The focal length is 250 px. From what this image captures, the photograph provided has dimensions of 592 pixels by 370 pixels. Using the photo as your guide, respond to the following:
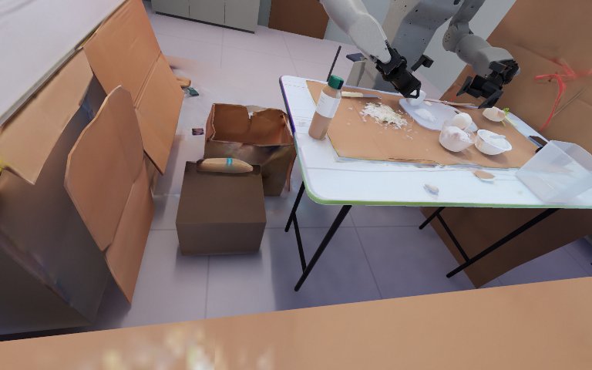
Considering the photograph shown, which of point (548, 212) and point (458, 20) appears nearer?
point (548, 212)

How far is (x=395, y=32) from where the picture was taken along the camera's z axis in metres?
1.10

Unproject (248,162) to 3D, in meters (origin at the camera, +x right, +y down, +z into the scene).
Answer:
(-0.237, -0.114, 1.263)

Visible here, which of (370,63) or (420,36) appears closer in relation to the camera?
(420,36)

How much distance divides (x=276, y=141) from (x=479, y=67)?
1.05m

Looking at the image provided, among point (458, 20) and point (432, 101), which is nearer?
point (432, 101)

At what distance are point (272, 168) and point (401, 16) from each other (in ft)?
2.90

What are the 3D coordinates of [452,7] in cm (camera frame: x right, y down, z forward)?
(62.2, -70.5, 100.1)

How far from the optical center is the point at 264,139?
1.54 m

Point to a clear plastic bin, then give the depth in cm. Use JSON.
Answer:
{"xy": [543, 176], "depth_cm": 74.7}

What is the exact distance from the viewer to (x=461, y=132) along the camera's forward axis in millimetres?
794

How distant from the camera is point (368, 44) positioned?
2.647 feet

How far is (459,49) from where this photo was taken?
117.9 cm

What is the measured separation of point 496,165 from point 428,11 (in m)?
0.67

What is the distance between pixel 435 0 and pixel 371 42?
427 millimetres

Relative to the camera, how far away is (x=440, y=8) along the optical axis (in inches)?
39.33

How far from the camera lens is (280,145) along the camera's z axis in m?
1.22

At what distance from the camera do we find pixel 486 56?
1015 millimetres

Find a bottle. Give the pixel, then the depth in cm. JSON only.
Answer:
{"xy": [330, 98], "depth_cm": 60.6}
